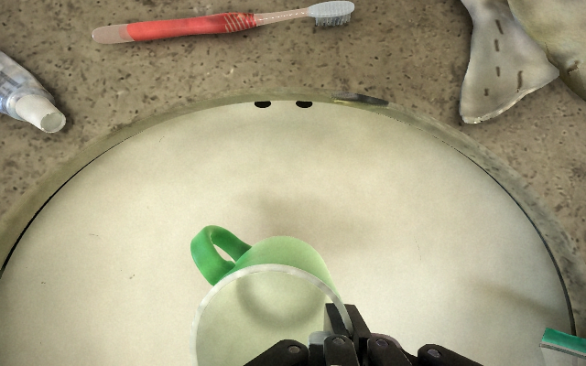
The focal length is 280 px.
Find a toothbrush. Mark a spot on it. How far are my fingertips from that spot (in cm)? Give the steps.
Where the fingertips would meet: pixel (338, 320), depth ≈ 15.8 cm
Toothbrush: pixel (337, 9), depth ≈ 19.9 cm
Ahead = object depth − fingertip depth = 19.9 − 15.8 = 4.1 cm
Right of the fingertips ≈ 0.6 cm
Down from the fingertips ≈ -19.9 cm
Straight-line distance = √(ahead² + right² + down²) = √(4.1² + 0.6² + (-19.9)²) = 20.3 cm
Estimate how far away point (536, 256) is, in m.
0.228
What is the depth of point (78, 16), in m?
0.211
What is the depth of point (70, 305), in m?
0.254
